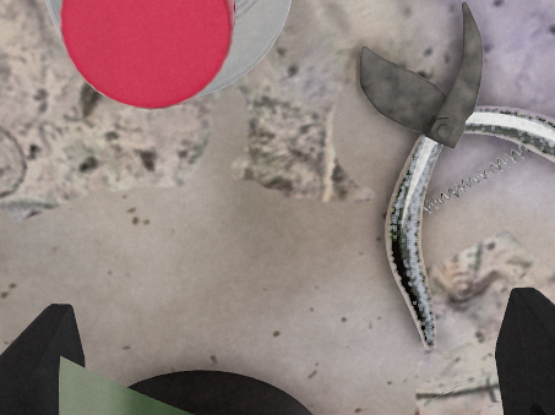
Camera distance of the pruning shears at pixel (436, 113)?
0.345 meters.
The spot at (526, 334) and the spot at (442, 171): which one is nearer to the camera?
The spot at (526, 334).
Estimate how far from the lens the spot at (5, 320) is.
0.390 meters.
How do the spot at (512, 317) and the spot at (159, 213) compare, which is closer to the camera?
The spot at (512, 317).
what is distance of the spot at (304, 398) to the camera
0.422 meters.
